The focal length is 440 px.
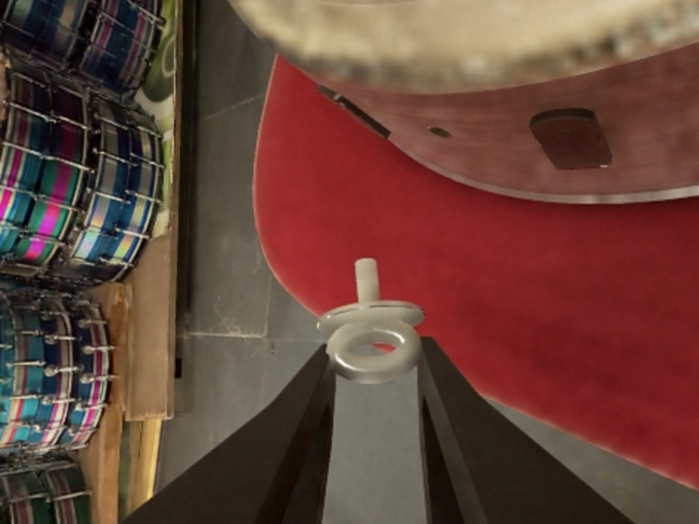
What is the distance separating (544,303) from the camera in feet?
0.561

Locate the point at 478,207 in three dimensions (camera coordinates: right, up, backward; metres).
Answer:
(0.059, 0.023, -0.197)

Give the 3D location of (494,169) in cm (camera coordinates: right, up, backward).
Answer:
(5.4, 3.3, -16.1)

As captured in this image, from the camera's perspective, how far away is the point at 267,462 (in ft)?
0.207

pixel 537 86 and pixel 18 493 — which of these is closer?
pixel 537 86

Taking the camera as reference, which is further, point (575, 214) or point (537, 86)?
point (575, 214)

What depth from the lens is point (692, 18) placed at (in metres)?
0.076

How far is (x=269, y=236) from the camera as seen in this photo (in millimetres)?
295

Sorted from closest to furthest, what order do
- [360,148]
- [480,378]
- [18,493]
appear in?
[480,378]
[360,148]
[18,493]

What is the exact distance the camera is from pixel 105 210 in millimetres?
1055

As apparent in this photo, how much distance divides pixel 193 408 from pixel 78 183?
1.800ft

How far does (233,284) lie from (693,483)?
3.194 ft

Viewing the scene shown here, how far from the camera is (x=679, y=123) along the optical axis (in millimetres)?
105

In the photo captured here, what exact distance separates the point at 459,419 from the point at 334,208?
19.5 cm

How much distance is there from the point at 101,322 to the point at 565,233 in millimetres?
1125

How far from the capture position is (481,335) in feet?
0.626

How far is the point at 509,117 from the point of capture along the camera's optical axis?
11.6cm
